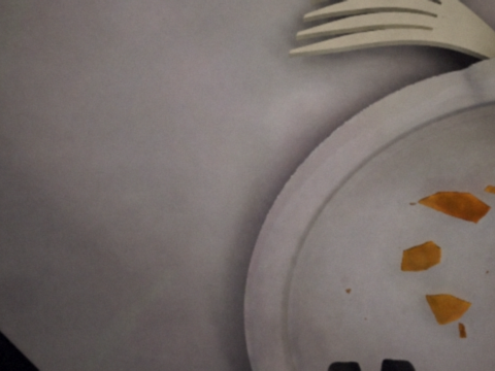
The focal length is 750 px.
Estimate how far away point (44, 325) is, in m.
0.234
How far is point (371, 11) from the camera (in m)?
0.178
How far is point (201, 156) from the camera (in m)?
0.204
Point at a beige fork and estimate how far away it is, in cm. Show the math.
Pixel: (425, 23)
Endpoints: (310, 28), (492, 30)
Apparent size = sqrt((492 - 310)^2 + (30 - 28)^2) = 182 px
Real size ≈ 4.3 cm
Depth = focal length * real size / apparent size = 750 * 4.3 / 182 = 17.7 cm
